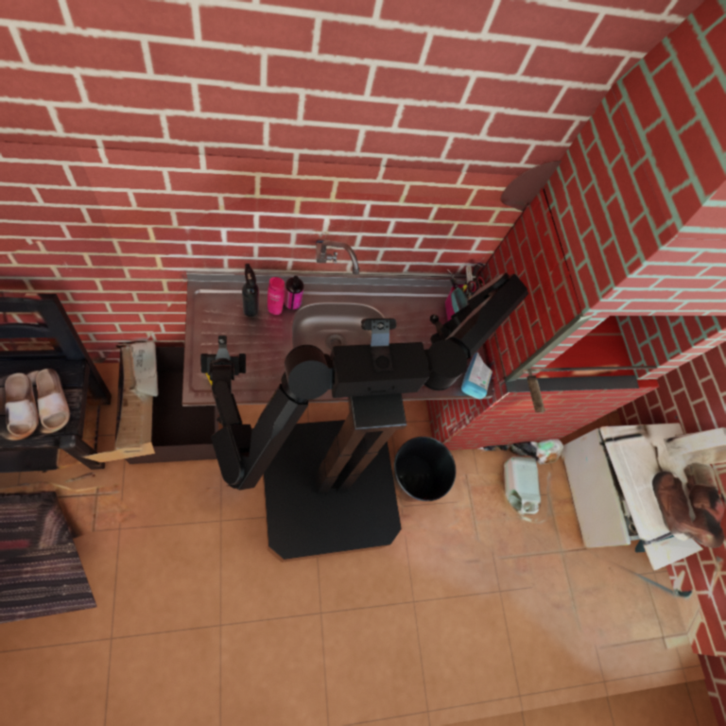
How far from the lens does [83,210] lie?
1.67 metres

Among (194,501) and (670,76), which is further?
(194,501)

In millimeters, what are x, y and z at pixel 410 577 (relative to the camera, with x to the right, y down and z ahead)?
(234, 1049, 2568)

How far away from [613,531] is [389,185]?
2.00m

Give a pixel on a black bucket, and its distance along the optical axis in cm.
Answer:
[413, 470], 278.6 cm

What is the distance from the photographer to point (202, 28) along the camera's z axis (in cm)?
118.7

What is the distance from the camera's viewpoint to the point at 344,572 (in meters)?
2.52

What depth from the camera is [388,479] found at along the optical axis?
250.1 centimetres

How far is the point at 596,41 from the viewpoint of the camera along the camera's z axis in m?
1.31

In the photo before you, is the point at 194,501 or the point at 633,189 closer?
the point at 633,189

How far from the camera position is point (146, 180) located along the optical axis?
5.183 feet

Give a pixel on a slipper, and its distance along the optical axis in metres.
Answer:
(52, 395), 2.092 metres

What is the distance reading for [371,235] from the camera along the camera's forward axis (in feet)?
6.39

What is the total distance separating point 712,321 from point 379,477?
149.0 centimetres

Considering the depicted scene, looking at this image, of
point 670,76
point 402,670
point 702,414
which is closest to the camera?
point 670,76

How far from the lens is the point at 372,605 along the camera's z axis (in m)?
2.48

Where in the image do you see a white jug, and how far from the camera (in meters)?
[519,490], 2.722 meters

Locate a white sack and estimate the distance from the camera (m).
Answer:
(149,379), 2.412 m

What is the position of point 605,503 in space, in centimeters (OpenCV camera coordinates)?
(121.3, 70.2, 262.2)

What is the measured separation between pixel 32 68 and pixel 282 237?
2.824 ft

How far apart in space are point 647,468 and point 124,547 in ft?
8.20
